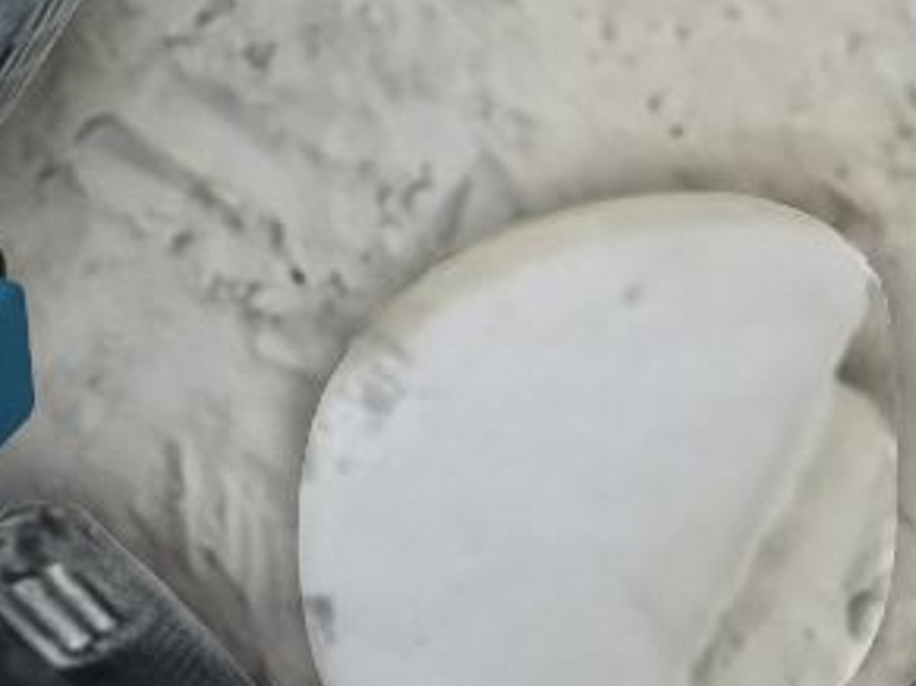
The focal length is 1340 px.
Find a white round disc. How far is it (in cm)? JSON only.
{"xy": [568, 495], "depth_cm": 28.9}
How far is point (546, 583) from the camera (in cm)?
29.9
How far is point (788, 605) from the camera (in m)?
0.290
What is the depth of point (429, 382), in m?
0.281
